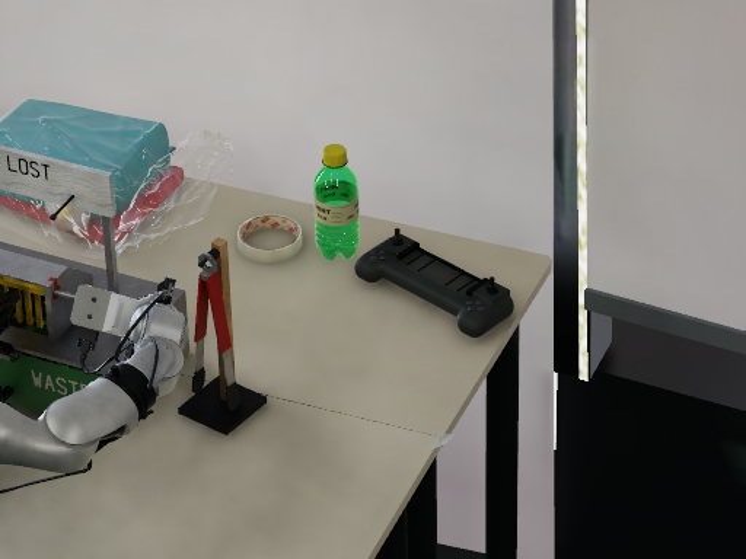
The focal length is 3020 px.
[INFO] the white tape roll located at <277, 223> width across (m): 0.08
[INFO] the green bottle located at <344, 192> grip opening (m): 0.06
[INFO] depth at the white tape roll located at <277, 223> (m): 4.01
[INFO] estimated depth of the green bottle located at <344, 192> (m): 3.88
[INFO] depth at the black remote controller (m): 3.82
